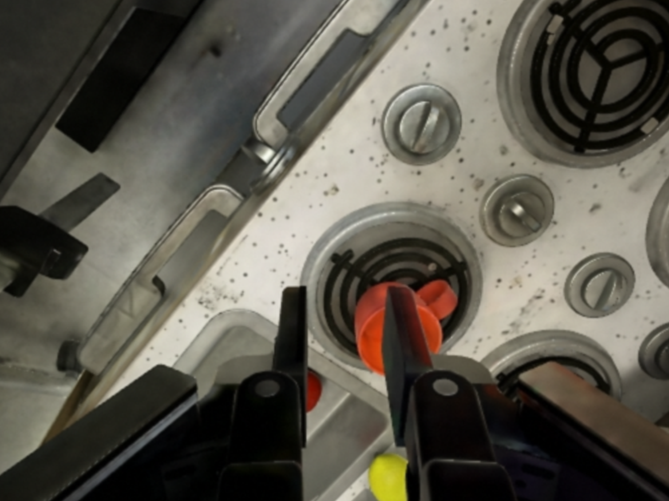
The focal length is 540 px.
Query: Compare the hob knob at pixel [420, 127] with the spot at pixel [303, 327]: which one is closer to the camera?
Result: the spot at pixel [303, 327]
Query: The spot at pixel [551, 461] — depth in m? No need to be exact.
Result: about 0.09 m
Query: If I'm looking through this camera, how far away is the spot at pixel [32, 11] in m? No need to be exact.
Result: about 0.18 m
